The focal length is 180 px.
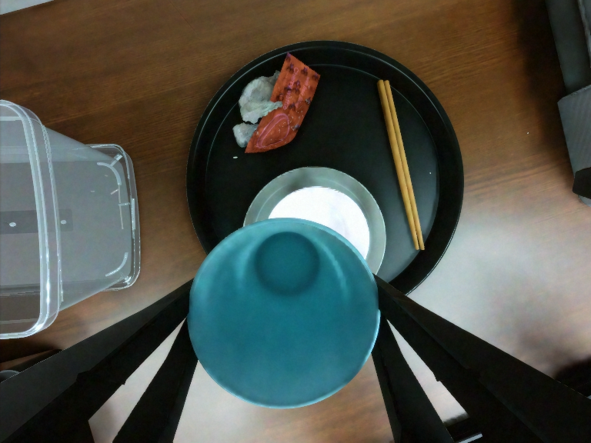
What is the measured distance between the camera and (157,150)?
0.814ft

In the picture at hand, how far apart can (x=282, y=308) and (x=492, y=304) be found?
0.35 metres

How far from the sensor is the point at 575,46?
10.11 inches

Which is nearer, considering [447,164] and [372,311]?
[372,311]

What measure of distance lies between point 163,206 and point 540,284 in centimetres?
56.9

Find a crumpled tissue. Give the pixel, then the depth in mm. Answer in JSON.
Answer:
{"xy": [254, 96], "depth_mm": 227}

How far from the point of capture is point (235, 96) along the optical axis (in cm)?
24.0

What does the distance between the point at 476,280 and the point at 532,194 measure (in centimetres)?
15.4

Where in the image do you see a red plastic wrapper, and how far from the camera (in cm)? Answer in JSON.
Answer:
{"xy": [298, 84], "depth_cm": 22.9}

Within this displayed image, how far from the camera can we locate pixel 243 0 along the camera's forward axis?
24.9 cm

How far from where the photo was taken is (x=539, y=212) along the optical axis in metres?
0.28

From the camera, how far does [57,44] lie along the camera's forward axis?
0.24 metres

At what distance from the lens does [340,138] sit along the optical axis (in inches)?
10.07

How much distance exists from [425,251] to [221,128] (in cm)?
33.0

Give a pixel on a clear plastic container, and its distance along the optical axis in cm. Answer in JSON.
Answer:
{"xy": [134, 266], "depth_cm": 24.1}

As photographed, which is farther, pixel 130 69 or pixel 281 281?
pixel 130 69

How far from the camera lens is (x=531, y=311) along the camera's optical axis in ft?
0.93

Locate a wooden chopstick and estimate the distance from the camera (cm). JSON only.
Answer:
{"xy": [412, 204], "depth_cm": 25.7}

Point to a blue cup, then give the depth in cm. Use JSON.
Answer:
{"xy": [282, 296], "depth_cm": 15.2}

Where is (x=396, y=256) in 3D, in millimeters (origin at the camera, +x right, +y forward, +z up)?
(145, 265, -50)

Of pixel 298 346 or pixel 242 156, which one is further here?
pixel 242 156

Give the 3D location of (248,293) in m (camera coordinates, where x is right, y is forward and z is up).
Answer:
(-0.032, 0.127, -0.050)
